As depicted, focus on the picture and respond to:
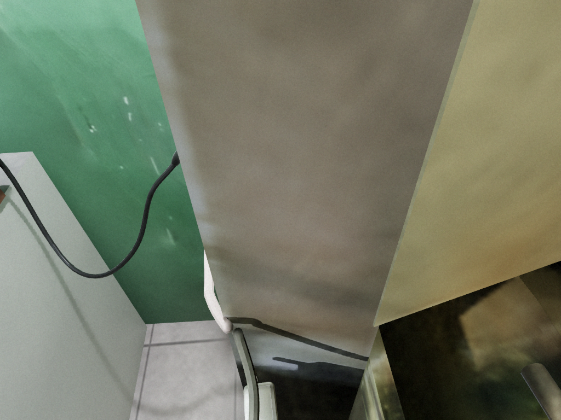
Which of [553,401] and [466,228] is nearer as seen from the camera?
[466,228]

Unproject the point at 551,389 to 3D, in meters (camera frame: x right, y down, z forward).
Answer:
(0.266, 0.177, 0.350)

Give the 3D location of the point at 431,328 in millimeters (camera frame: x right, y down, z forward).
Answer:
(229, 180, 540)

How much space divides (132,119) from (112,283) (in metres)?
0.599

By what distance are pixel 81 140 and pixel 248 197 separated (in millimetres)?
738

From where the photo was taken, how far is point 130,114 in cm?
75.3

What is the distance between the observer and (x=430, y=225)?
0.229 m

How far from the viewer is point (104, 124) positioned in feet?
2.519

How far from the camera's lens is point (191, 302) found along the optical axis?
1313 millimetres

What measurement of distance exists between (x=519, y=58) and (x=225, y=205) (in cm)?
16.0

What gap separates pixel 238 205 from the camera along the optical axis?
8.29 inches

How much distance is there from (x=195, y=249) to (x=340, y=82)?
3.249 ft

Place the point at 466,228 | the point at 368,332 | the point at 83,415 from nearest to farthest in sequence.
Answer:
the point at 466,228 < the point at 368,332 < the point at 83,415

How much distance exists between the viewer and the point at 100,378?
1.012m

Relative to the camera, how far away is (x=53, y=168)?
845mm

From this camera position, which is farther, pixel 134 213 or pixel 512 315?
pixel 134 213

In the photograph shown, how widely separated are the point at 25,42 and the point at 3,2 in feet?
0.215

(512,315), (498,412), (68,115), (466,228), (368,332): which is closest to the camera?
(466,228)

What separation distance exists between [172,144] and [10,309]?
45.6 cm

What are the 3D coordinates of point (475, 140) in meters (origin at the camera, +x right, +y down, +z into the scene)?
(0.101, -0.036, 0.185)

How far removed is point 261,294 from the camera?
0.278 m

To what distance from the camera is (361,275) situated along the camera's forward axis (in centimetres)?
27.0
